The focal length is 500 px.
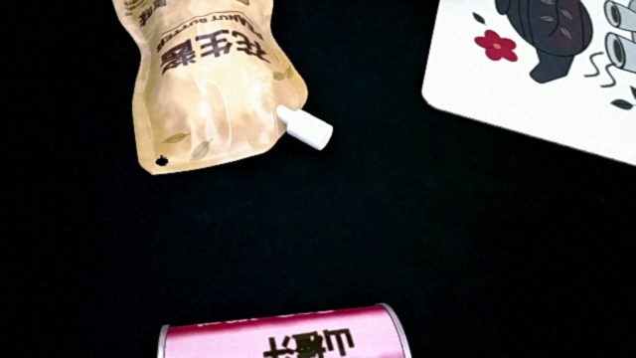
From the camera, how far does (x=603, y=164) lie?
32.3 cm

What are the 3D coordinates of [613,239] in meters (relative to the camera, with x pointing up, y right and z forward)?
(-0.035, 0.172, 0.289)

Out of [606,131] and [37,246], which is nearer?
[37,246]

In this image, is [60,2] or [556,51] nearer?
[60,2]

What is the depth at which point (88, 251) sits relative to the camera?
0.241 metres

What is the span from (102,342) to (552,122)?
0.299m

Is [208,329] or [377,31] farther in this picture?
[377,31]

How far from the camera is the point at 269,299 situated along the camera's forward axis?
0.239 meters

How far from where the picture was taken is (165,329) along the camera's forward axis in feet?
0.598

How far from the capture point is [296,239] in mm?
260

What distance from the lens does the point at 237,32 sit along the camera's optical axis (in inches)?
12.30

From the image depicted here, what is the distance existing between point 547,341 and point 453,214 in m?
0.080

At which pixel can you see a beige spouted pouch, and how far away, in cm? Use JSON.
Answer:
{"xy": [200, 113], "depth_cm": 28.5}

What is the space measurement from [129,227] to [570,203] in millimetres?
253

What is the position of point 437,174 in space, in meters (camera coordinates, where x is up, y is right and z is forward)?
(0.003, 0.072, 0.299)

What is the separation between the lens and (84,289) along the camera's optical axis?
9.06 inches

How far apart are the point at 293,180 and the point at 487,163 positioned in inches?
4.84

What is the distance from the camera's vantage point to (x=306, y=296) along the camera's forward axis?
0.243 metres
